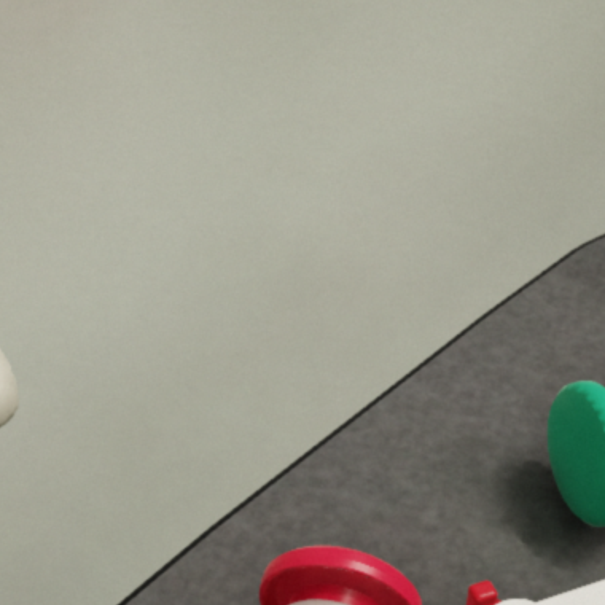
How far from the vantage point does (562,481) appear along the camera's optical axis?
1.066ft

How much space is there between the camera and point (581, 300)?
39.9 centimetres

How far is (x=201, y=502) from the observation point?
4.260 feet

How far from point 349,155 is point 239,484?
690 millimetres

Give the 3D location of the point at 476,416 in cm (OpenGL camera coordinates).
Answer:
(5.3, -3.4, -35.7)

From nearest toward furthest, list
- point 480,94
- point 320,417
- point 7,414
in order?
point 7,414 → point 320,417 → point 480,94

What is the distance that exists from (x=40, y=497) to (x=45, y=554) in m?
0.082

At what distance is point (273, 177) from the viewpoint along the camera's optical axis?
1790 mm

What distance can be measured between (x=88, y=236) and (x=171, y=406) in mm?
374

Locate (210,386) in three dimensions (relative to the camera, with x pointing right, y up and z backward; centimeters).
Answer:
(-11.2, -10.2, -144.1)

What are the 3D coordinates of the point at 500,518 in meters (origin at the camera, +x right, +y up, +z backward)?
(0.055, -0.060, -0.327)

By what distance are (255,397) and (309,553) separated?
3.801 ft

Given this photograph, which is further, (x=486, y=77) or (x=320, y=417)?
(x=486, y=77)

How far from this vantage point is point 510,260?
5.346ft

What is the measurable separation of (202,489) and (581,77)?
1.090 m

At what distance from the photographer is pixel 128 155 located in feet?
6.041

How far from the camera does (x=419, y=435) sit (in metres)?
0.351

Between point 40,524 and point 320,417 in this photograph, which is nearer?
point 40,524

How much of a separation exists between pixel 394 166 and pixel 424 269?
0.257 meters

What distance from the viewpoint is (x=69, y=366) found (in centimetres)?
146.9

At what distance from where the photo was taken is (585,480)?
0.312 meters

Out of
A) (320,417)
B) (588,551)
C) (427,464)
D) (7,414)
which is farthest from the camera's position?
(320,417)
